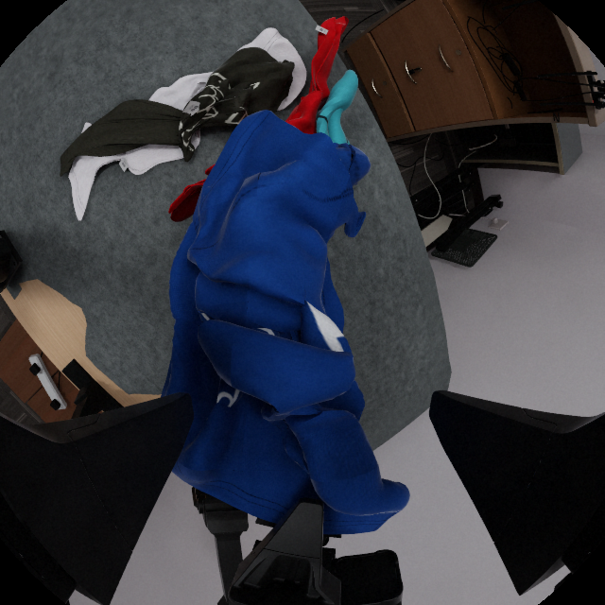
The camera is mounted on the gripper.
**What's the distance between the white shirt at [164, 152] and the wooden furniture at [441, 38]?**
0.964 m

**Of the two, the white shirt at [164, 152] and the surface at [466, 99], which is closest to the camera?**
the white shirt at [164, 152]

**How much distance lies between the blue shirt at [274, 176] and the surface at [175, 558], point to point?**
1.071 m

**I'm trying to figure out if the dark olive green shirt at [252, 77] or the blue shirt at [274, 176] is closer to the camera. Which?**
the blue shirt

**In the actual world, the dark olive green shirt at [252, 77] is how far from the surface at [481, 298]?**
1.049 m

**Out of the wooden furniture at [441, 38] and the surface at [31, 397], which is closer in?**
the wooden furniture at [441, 38]

